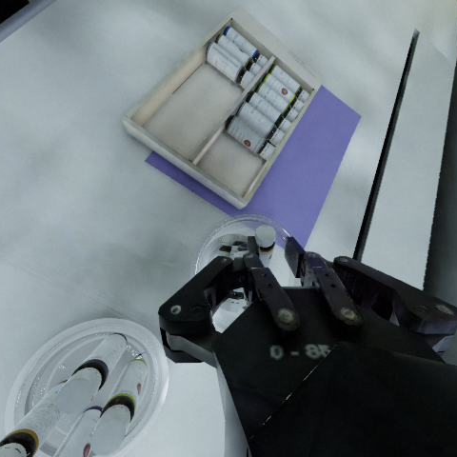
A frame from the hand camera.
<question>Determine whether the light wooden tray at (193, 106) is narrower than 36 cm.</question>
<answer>yes</answer>
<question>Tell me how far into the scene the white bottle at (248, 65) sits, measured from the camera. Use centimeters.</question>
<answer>roughly 28.0 cm</answer>
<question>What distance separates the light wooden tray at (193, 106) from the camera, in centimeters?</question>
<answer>roughly 26.7 cm</answer>
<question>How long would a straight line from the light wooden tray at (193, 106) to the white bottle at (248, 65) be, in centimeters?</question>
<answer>roughly 11.0 cm</answer>
